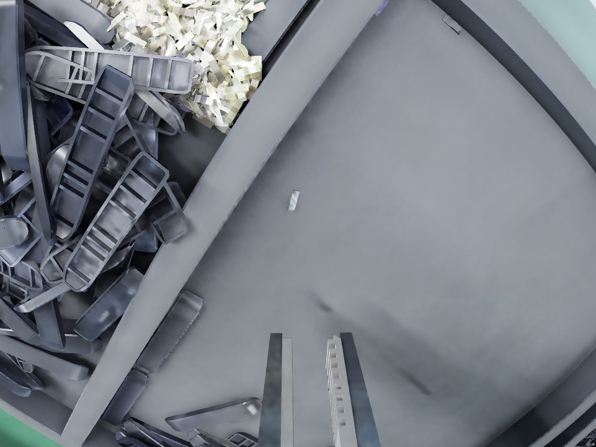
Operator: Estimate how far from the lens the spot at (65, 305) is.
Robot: ~16.9 centimeters
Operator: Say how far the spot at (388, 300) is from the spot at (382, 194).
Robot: ~4.9 centimeters
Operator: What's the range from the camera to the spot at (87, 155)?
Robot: ~10.9 centimeters
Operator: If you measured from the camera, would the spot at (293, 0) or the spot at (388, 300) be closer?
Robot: The spot at (293, 0)
